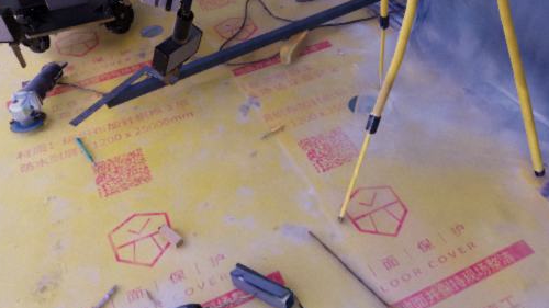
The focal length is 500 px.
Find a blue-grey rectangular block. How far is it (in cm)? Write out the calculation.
Pixel: (250, 284)
Edge pixels: (230, 271), (293, 303)
Apparent size = √((293 - 230)² + (303 - 271)²) = 71 px
True size ≈ 15.3 cm
Depth = focal length · true size / apparent size = 500 · 15.3 / 71 = 107.7 cm
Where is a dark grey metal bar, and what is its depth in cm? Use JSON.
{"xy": [357, 4], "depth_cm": 181.2}
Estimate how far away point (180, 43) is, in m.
1.317
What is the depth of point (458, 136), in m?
1.427
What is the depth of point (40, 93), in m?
1.537
